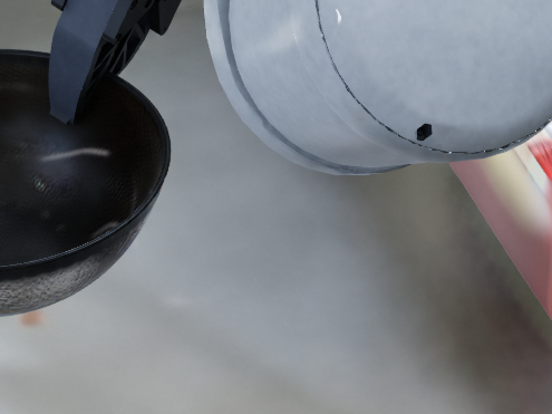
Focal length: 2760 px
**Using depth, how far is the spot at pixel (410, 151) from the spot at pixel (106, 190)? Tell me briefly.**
Looks like 42.6 centimeters.

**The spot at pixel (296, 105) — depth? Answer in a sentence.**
The camera is 99.6 centimeters from the spot at pixel (296, 105).

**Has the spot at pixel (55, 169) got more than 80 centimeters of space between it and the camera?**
yes

